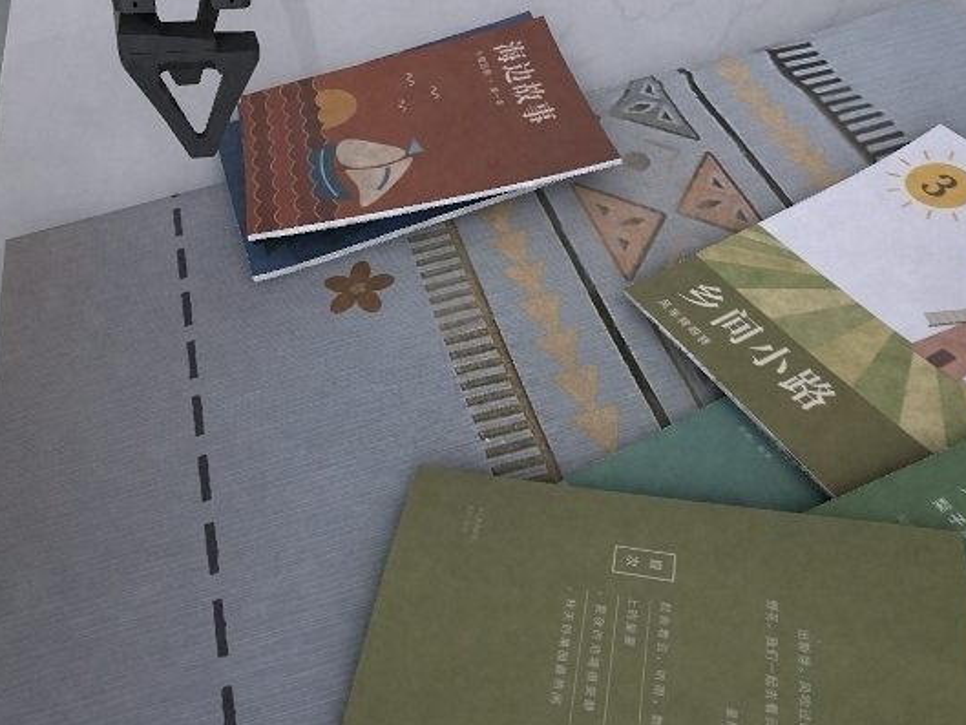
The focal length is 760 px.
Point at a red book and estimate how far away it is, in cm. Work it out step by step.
Location: (490, 119)
Endpoints: (244, 173), (580, 89)
Size in pixels = sqrt((580 - 244)^2 + (173 - 89)^2) = 346 px
Actual size: about 22.6 cm
Distance = focal length * actual size / size in pixels = 760 * 22.6 / 346 = 49.6 cm
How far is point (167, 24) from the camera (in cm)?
37.3
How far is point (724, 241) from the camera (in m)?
0.424
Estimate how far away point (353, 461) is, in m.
0.385
